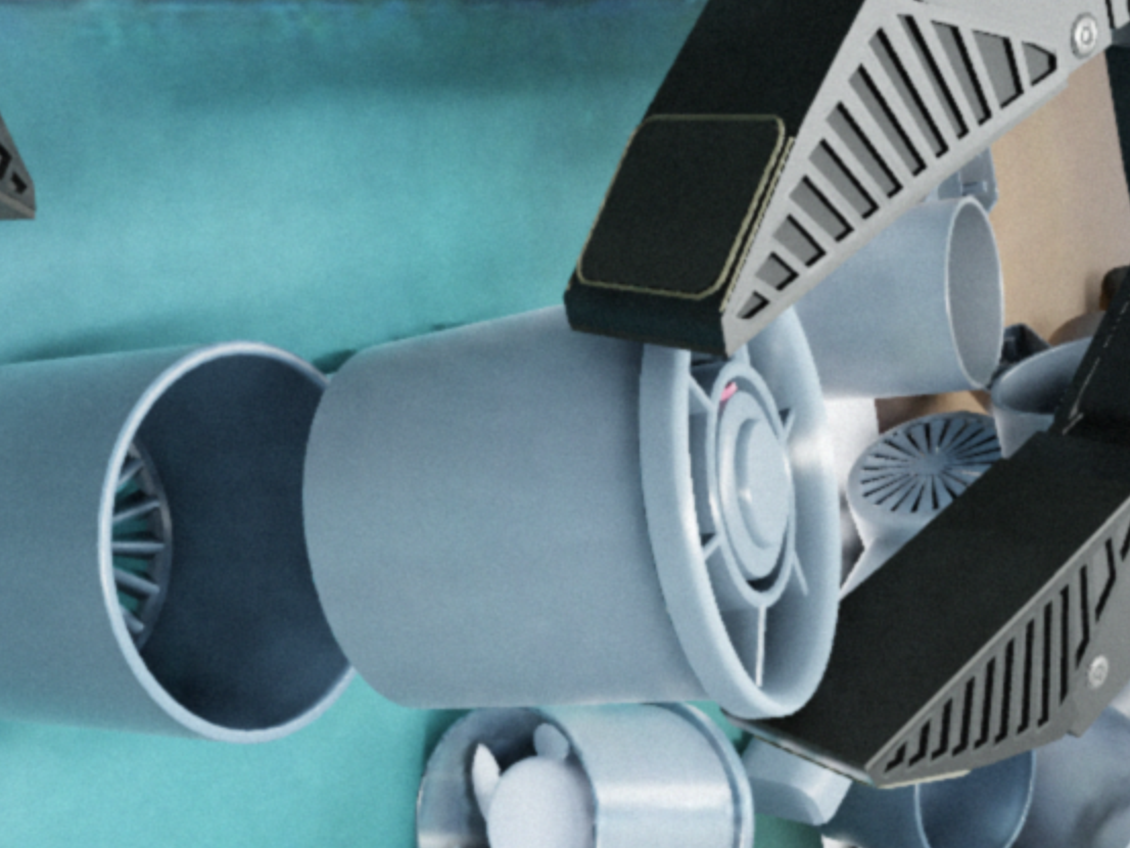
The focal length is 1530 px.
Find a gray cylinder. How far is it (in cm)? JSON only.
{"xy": [479, 473], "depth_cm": 18.6}
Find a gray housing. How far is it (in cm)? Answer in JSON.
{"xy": [25, 597], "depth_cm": 21.6}
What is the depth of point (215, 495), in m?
0.27
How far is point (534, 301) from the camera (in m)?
0.38
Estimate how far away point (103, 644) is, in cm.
21.1
